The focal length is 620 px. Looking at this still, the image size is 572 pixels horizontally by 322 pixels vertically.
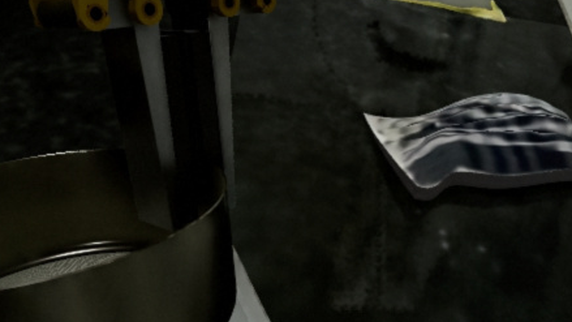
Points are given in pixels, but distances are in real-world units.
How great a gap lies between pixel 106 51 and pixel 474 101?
33.4cm

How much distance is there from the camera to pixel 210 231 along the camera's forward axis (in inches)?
7.15

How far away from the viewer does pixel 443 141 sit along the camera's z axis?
436 millimetres

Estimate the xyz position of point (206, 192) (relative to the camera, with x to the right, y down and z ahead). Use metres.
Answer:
(-0.029, 0.012, 0.233)

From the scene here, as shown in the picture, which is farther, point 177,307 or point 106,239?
point 106,239

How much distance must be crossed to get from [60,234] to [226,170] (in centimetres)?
7.7

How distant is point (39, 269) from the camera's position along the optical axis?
9.94 inches

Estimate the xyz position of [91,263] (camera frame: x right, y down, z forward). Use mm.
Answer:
(-77, 41, 253)

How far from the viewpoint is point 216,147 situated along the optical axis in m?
0.234

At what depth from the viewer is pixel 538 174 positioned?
16.82 inches

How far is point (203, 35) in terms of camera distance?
222 mm

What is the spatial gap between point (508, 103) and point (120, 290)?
0.396 meters

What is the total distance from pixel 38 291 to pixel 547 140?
0.393m

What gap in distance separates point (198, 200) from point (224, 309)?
0.057 metres

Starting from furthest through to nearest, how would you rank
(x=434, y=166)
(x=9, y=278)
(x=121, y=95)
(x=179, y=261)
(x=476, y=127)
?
(x=476, y=127)
(x=434, y=166)
(x=9, y=278)
(x=121, y=95)
(x=179, y=261)

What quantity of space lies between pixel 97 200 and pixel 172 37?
0.083 meters

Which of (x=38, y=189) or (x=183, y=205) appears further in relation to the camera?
(x=38, y=189)

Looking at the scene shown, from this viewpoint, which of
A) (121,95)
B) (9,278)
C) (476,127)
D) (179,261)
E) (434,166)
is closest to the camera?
(179,261)

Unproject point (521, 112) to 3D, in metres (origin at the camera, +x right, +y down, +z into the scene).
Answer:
(0.181, -0.037, 0.471)

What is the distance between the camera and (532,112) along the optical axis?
47.5 centimetres

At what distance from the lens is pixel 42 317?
5.90 inches

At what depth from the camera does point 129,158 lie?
0.230 meters

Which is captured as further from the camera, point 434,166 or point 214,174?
point 434,166
